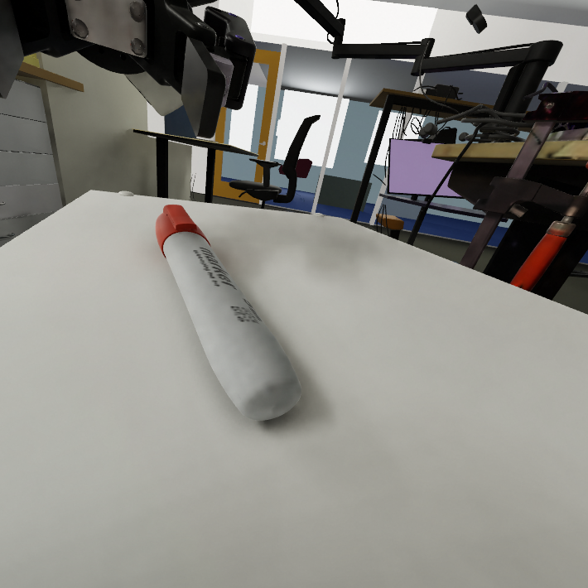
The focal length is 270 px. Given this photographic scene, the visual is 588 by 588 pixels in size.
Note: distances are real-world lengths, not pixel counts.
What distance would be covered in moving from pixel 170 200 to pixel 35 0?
0.180 metres

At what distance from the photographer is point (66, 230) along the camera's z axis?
0.131 meters

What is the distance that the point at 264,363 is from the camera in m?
0.051

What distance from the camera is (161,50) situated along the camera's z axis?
12.3 cm

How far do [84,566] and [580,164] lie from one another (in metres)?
0.528

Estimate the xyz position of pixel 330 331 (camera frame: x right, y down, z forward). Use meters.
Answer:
(0.010, 0.014, 0.096)

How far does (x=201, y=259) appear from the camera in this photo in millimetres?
87

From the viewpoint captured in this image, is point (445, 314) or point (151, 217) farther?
point (151, 217)

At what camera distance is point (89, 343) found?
63 mm

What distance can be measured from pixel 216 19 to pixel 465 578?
22.0 centimetres

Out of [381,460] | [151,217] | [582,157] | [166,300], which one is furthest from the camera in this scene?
[582,157]

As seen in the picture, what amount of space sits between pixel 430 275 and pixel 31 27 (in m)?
0.236

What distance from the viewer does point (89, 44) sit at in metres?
0.127

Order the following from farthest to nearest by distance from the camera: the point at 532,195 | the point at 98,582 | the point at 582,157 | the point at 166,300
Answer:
1. the point at 532,195
2. the point at 582,157
3. the point at 166,300
4. the point at 98,582

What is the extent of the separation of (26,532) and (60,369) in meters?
0.033

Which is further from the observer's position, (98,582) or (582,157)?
(582,157)

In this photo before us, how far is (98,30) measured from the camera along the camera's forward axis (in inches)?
4.48

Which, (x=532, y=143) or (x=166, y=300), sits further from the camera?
(x=532, y=143)

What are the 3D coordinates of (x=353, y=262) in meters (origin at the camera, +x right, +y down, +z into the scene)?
(0.035, -0.019, 0.186)

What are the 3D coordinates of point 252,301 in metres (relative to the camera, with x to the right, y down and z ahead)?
(-0.018, 0.004, 0.104)

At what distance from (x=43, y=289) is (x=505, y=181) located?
0.490 meters

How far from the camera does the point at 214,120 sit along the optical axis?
10.0 cm

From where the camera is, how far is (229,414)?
5.5 centimetres
